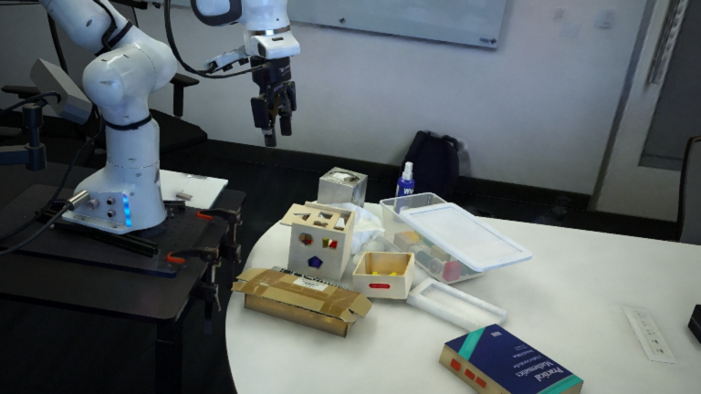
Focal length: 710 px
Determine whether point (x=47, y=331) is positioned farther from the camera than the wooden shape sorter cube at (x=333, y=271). Yes
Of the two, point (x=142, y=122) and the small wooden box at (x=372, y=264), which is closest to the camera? Point (x=142, y=122)
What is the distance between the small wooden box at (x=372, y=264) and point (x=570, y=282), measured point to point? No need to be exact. Roughly 0.6 m
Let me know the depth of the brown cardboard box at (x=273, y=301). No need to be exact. Roughly 1.6 m
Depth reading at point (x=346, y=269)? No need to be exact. Roughly 1.9 m
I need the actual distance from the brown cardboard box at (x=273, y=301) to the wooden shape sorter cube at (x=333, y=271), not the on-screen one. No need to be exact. Roughly 0.2 m
